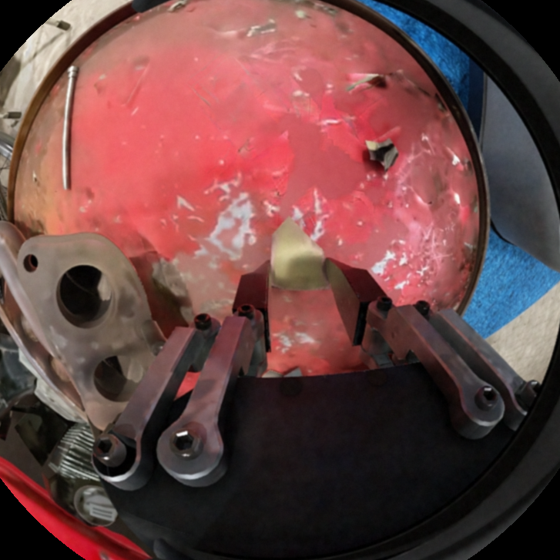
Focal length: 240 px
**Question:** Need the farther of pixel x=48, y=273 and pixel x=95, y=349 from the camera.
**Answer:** pixel x=95, y=349

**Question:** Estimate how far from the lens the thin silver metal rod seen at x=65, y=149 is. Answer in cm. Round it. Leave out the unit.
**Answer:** 12

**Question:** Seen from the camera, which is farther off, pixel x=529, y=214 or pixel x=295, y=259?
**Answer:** pixel x=529, y=214

